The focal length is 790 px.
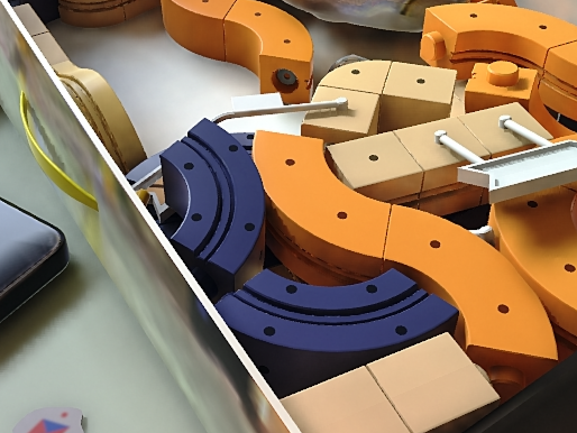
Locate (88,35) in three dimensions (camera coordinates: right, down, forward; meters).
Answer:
(-0.146, -0.132, 0.581)

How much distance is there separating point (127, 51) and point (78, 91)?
13.9 cm

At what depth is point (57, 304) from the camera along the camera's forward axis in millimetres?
395

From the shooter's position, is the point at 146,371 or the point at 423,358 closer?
the point at 423,358

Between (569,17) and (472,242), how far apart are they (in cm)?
25.3

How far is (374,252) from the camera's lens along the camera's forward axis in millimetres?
324

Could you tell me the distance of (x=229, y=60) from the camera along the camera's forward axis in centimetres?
55.2

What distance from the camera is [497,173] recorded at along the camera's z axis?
13.28 inches

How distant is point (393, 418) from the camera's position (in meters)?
0.265

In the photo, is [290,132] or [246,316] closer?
[246,316]

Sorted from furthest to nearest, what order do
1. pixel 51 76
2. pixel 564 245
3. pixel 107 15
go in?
pixel 107 15
pixel 51 76
pixel 564 245

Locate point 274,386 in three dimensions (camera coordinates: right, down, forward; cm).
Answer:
(-0.5, 6.6, 30.4)

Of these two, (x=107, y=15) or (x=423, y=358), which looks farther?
(x=107, y=15)

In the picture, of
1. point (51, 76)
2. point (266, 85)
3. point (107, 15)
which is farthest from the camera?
point (107, 15)

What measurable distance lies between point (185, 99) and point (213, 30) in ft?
0.181

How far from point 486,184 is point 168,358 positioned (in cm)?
15.9

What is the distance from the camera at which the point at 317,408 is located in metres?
0.268

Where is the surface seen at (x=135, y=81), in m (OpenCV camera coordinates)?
(-0.103, -0.091, 0.537)

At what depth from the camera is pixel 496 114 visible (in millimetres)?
395

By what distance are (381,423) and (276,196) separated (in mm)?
118

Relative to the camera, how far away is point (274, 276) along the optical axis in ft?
1.029

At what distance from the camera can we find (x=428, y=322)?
0.297 metres

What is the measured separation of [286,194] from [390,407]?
0.114 metres
